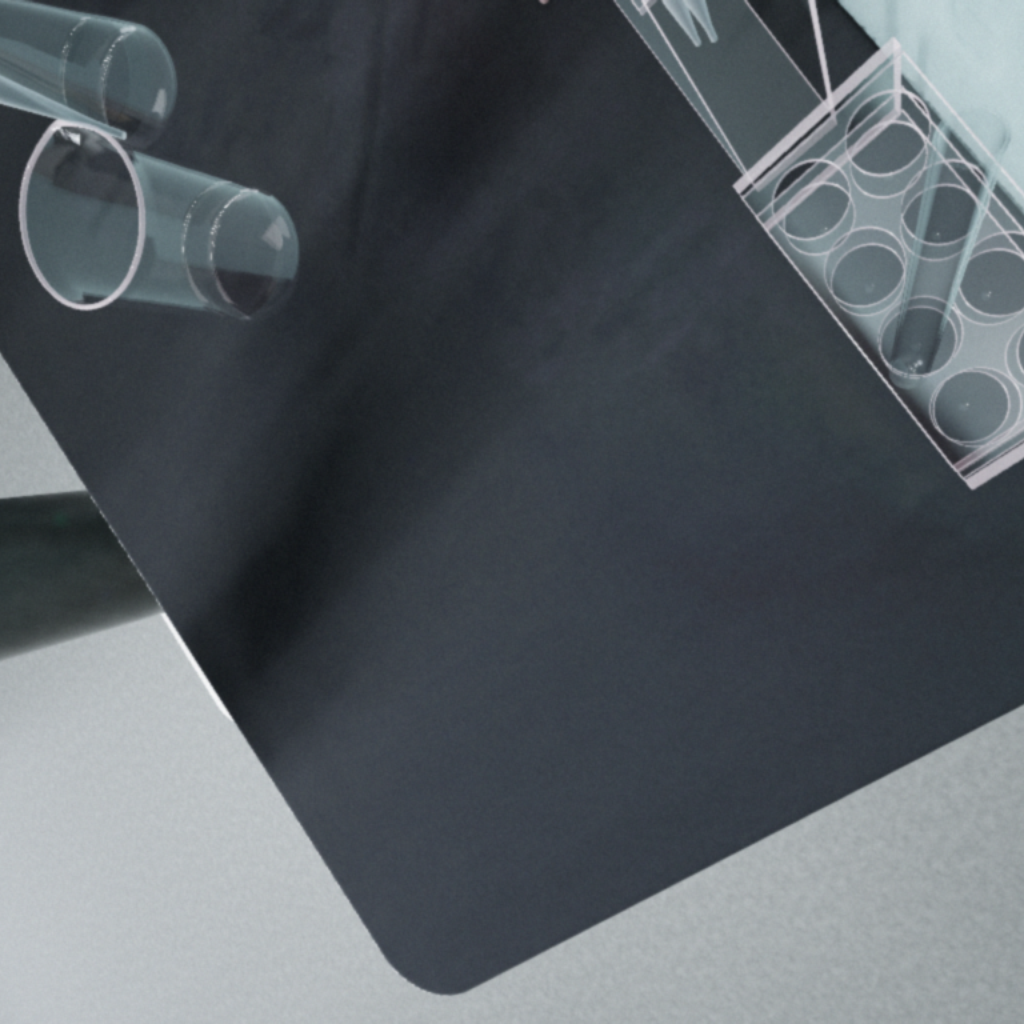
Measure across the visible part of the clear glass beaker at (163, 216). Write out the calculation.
Physical span ≈ 8.8 cm
Edges: (131, 309), (183, 161)
Span in the image = sqrt((183 - 131)^2 + (309 - 161)^2) = 157 px
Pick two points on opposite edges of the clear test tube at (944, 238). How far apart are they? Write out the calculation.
Physical span ≈ 1.9 cm
Edges: (916, 229), (973, 248)
Span in the image = sqrt((973 - 916)^2 + (248 - 229)^2) = 60 px
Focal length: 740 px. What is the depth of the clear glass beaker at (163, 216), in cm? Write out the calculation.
Distance = focal length * physical span / span in the image = 740 * 8.8 / 157 = 41.5 cm
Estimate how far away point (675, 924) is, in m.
1.290
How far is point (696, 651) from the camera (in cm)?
41.9
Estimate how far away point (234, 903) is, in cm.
172.7
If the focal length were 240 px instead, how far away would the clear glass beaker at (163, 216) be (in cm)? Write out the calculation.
Distance = focal length * physical span / span in the image = 240 * 8.8 / 157 = 13.5 cm
